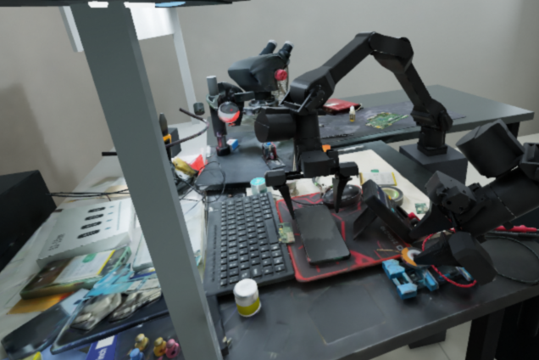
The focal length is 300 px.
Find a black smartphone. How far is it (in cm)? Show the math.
Pixel: (330, 240)
Edges: (301, 240), (338, 229)
Apparent size = √((338 − 301)² + (240 − 229)²) = 39 px
Actual size ≈ 7.8 cm
Distance from the camera = focal length × actual size ÷ apparent size = 300 × 7.8 ÷ 39 = 60.0 cm
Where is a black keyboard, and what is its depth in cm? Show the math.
Pixel: (255, 250)
Edges: (205, 252), (278, 234)
Apparent size = √((278 − 205)² + (252 − 234)²) = 75 px
Actual size ≈ 14.3 cm
Distance from the camera = focal length × actual size ÷ apparent size = 300 × 14.3 ÷ 75 = 57.2 cm
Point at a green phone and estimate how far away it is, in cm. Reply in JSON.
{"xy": [88, 271], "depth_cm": 56.4}
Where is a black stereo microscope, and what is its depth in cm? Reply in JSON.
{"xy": [252, 70], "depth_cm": 90.3}
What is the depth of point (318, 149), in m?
0.59
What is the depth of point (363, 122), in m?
1.20
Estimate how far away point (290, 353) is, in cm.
40.6
